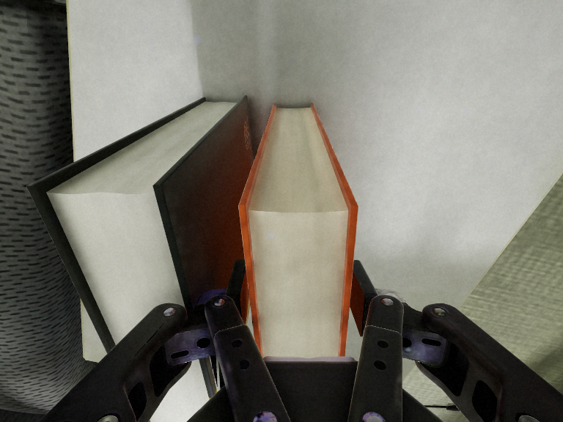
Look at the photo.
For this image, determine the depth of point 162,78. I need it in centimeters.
31.0
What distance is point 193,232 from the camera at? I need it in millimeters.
132
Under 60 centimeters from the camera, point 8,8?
yes
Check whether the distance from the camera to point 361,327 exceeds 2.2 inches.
yes
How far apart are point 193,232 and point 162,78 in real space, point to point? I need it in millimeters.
246
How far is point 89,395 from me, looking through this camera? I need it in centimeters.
8.1
